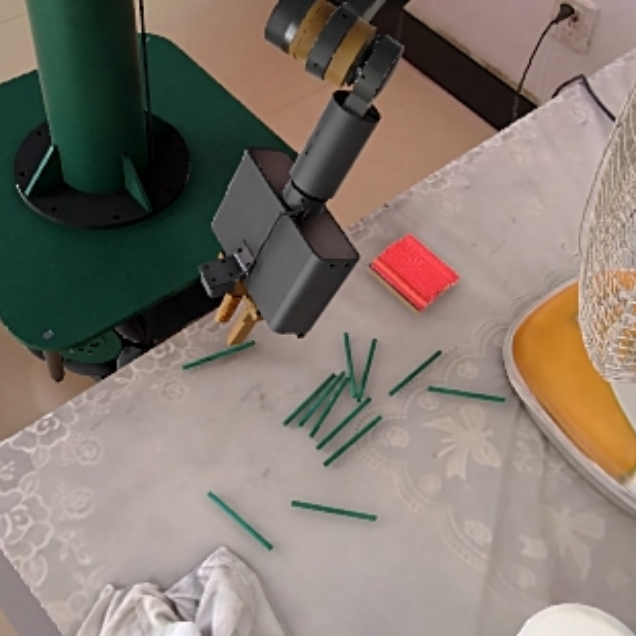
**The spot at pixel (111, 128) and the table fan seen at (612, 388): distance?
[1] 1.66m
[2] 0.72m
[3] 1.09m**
[2] 0.72m

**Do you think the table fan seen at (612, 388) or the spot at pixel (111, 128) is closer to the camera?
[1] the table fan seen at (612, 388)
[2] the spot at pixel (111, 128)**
[1] the table fan seen at (612, 388)

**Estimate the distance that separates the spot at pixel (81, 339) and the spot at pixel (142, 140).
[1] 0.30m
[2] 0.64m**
[1] 0.30m

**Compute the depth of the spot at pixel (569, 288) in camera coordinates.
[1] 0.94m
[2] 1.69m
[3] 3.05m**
[1] 0.94m

